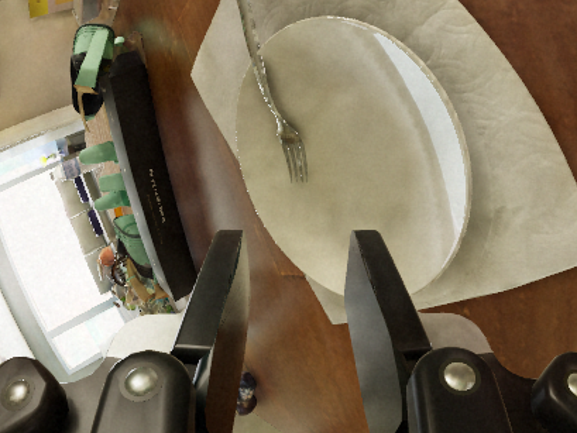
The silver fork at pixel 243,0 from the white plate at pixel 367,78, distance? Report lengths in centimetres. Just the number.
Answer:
12.2
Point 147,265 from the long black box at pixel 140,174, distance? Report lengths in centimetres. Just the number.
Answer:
23.7
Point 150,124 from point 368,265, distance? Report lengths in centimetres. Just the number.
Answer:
54.7
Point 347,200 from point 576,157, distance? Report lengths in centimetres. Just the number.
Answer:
17.5
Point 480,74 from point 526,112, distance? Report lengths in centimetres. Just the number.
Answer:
3.4
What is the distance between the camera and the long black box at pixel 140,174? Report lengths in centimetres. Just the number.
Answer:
52.9
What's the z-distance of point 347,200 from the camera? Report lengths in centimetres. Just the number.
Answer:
27.0
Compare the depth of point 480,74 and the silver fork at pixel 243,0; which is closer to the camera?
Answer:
point 480,74
